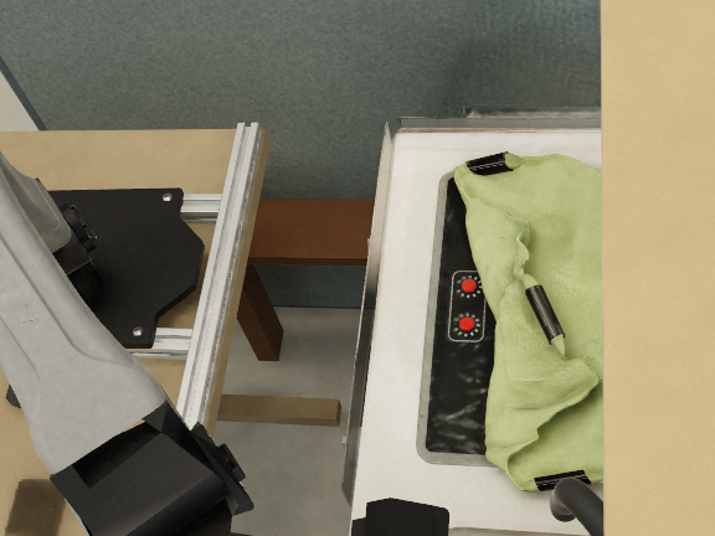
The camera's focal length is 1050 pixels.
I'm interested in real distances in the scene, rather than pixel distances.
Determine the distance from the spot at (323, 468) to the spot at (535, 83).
0.62 m
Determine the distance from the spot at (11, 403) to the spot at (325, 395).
0.65 m
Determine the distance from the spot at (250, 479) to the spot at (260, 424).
0.08 m
